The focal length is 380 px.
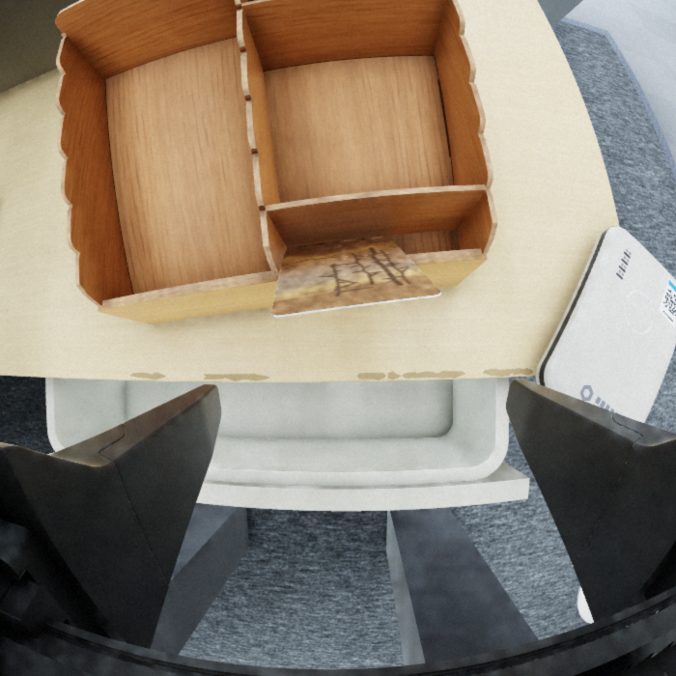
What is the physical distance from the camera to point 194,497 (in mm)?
86

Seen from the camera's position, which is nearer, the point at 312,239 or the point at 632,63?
the point at 312,239

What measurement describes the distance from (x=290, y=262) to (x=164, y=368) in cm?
11.4

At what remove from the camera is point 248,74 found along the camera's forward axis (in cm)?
12.8

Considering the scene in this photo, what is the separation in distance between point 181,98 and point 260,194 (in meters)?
0.094

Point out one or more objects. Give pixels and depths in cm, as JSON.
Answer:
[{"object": "brown picture card", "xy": [344, 277], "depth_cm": 14.0}, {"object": "flat white box", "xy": [618, 292], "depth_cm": 19.1}]

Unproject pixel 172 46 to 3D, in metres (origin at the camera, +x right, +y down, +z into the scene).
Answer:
(-0.088, -0.157, 0.152)

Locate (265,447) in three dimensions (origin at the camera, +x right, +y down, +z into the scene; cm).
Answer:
(-6.0, 9.1, 30.7)

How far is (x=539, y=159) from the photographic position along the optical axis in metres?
0.222

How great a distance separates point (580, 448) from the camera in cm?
7.4

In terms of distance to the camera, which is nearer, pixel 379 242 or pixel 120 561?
pixel 120 561

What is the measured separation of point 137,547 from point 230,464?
0.198m

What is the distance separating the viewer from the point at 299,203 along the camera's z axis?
0.476ft

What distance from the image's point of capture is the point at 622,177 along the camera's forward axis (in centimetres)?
93.9

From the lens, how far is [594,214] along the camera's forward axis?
0.713 feet

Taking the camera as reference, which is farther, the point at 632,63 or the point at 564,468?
the point at 632,63

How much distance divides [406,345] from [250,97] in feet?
0.495

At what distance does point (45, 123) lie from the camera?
248mm
